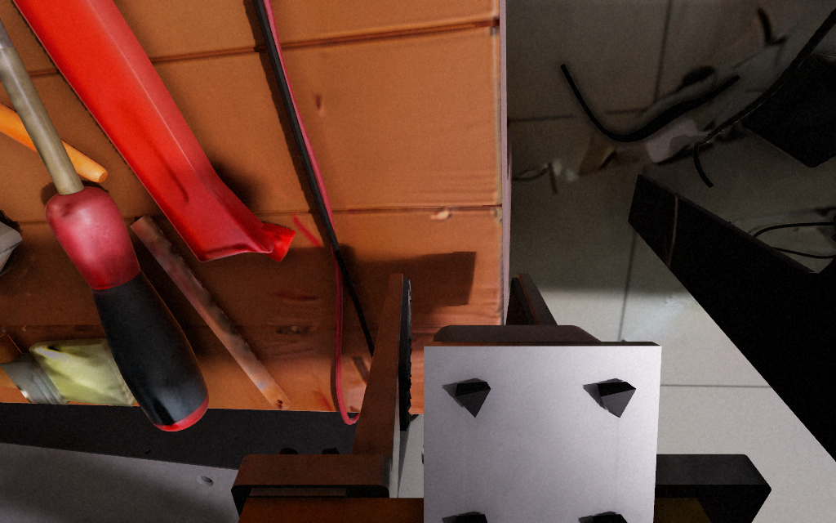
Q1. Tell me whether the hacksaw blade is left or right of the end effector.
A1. left

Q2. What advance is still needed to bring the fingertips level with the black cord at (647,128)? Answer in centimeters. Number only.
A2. 34.4

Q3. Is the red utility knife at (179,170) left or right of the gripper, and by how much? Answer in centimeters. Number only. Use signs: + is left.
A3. +9.8

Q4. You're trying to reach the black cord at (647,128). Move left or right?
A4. right

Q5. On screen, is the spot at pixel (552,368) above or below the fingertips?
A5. below

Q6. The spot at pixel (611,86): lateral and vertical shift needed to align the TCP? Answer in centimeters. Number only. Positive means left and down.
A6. [-18.4, -2.4]

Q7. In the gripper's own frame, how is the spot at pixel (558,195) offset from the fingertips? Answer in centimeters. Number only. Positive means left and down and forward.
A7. [-15.2, +9.8, +36.9]

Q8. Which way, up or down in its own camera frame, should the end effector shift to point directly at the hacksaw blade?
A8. down

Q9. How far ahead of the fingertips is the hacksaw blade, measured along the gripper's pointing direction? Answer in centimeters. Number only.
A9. 4.0

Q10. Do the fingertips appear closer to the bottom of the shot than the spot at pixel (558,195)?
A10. yes

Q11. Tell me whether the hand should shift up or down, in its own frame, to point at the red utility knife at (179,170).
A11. up

